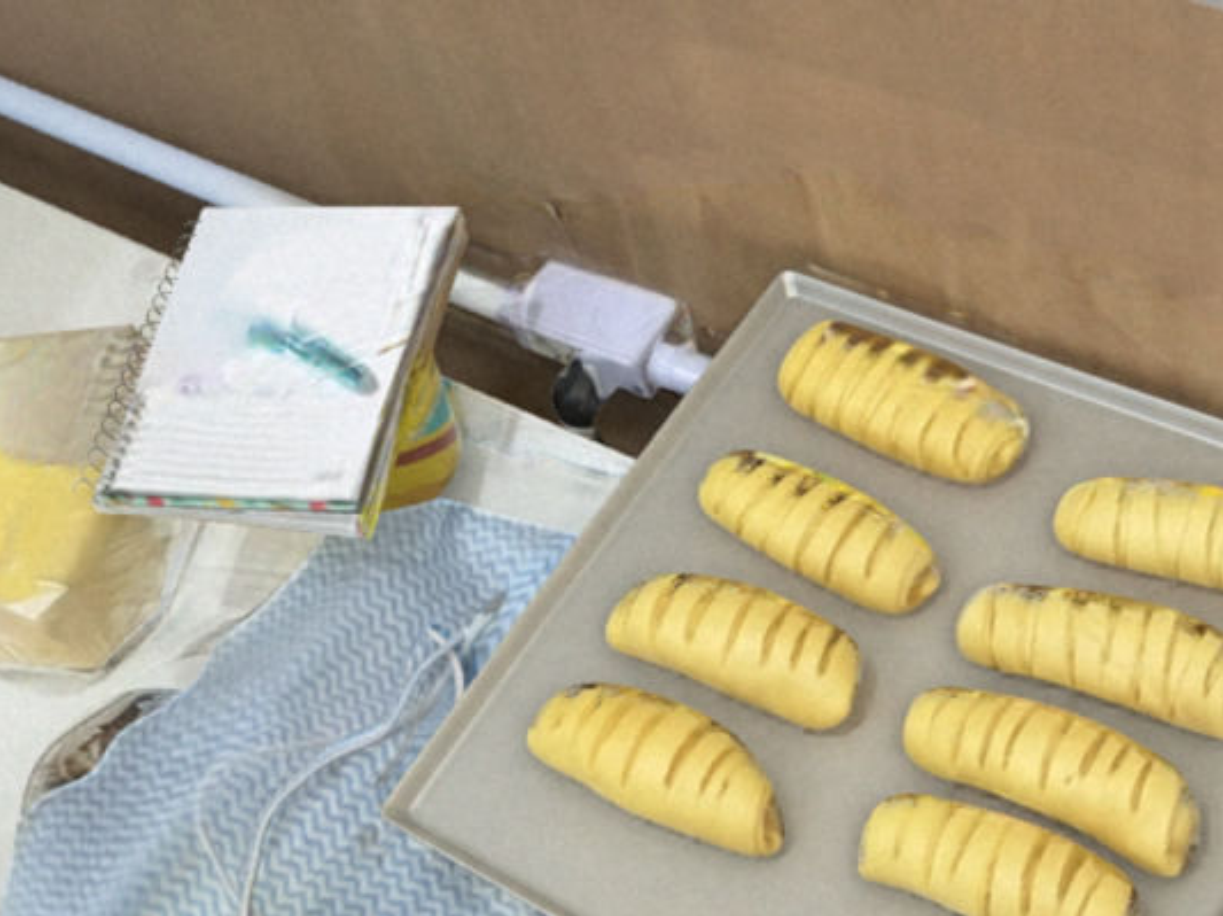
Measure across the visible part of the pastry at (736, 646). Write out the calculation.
True span ≈ 5.3 cm
Endpoints: (719, 690), (761, 588)
Span in the image = √((761 − 719)² + (690 − 588)²) = 110 px
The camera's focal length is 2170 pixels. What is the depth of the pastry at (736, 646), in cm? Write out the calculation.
Distance from the camera = focal length × true span ÷ span in the image = 2170 × 5.3 ÷ 110 = 104.6 cm
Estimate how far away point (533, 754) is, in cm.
104.2
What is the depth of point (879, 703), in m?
1.029
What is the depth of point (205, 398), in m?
1.184
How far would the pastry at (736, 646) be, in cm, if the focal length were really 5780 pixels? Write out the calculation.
Distance from the camera = focal length × true span ÷ span in the image = 5780 × 5.3 ÷ 110 = 278.5 cm
